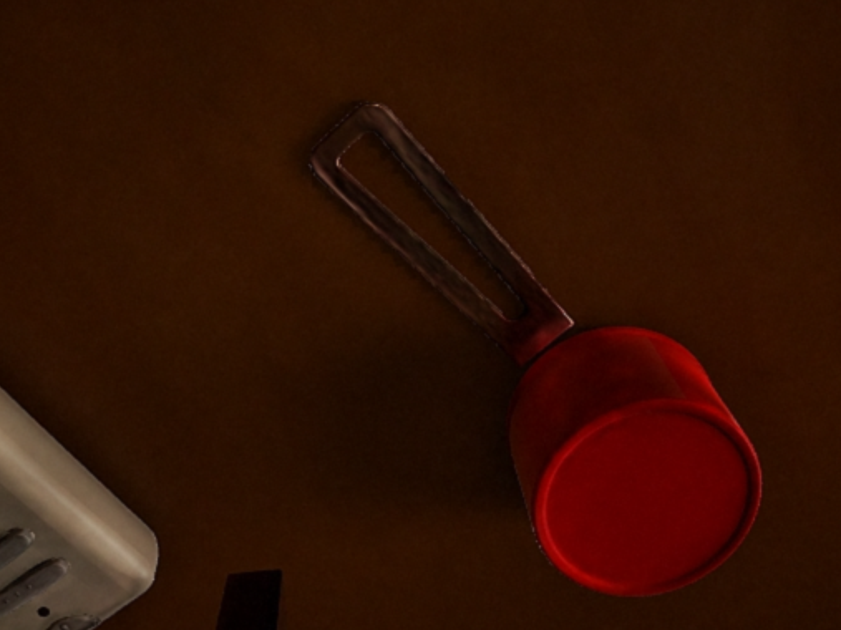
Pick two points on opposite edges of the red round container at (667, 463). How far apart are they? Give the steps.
Actual size ≈ 6.0 cm
Edges: (551, 348), (698, 578)
Size in pixels = √((698 - 551)² + (578 - 348)²) = 273 px
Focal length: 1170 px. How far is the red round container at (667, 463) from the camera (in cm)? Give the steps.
Distance = focal length · actual size / size in pixels = 1170 · 6.0 / 273 = 25.7 cm
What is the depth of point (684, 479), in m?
0.246
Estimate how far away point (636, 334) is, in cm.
26.7
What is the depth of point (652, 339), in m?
0.266
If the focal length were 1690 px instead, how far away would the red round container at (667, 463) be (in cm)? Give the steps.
Distance = focal length · actual size / size in pixels = 1690 · 6.0 / 273 = 37.1 cm
